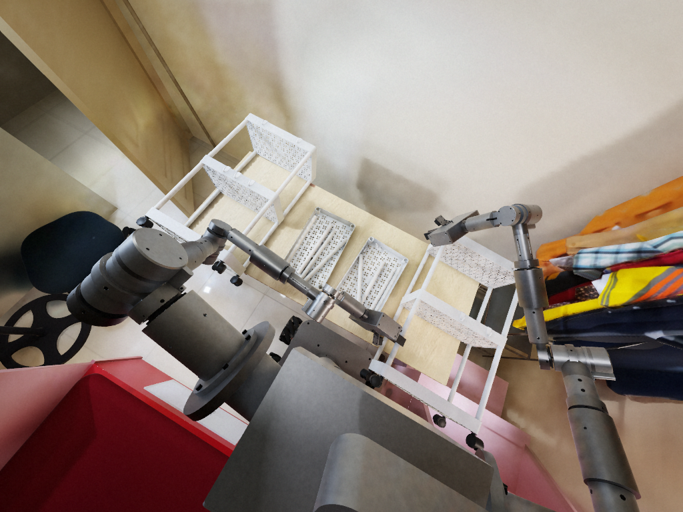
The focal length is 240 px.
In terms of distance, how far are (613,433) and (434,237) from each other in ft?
1.77

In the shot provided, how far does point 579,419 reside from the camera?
464 mm

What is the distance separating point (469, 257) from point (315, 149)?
0.76m

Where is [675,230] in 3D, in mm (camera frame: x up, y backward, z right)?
(74, -695, 964)

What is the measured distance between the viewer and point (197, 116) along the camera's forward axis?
6.107 ft

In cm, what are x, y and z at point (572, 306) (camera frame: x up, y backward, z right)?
(-19.4, -92.7, 88.9)

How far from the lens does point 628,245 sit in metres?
0.76

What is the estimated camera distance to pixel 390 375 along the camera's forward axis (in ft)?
2.41

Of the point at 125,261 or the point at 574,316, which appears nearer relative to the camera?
the point at 125,261

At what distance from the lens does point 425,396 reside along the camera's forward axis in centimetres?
72.4

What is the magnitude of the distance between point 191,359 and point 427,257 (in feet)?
3.20

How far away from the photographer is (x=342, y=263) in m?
1.04

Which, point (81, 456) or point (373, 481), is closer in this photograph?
point (373, 481)

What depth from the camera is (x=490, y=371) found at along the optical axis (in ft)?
2.55

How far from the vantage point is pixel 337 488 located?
0.14 m

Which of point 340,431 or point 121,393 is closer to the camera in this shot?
point 340,431

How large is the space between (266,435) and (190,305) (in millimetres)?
201
